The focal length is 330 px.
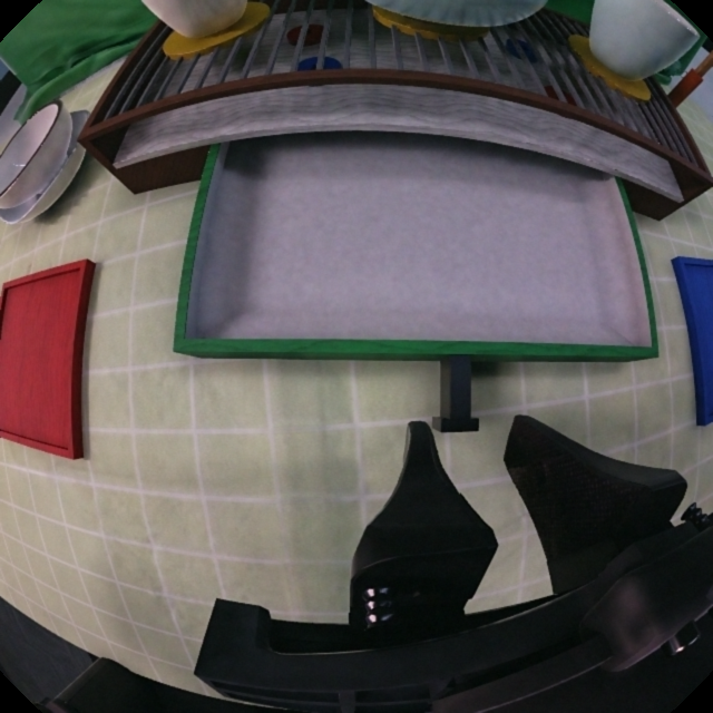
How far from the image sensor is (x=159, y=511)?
0.530 feet

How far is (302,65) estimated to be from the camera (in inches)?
5.70

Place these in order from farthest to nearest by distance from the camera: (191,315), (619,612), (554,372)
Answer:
(554,372)
(191,315)
(619,612)

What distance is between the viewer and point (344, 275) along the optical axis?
0.549 ft

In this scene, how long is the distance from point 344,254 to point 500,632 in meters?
0.168

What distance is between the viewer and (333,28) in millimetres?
157

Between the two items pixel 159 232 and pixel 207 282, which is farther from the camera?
pixel 159 232

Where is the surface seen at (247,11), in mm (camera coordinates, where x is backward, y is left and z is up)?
(-122, 73, 231)

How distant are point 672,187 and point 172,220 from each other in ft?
1.210

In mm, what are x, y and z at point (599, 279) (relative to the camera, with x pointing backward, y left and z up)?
(-165, -156, 50)

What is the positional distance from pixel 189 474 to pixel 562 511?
0.596 ft

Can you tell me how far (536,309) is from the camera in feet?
0.539

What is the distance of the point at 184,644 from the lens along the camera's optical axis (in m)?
0.149

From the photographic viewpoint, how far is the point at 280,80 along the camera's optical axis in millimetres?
112

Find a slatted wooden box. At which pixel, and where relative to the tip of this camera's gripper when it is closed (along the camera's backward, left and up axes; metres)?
(340, 211), offset (-0.052, 0.053, 0.114)

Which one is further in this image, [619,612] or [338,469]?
[338,469]

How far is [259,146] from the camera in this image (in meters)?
0.171

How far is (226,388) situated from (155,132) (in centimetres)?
17.3
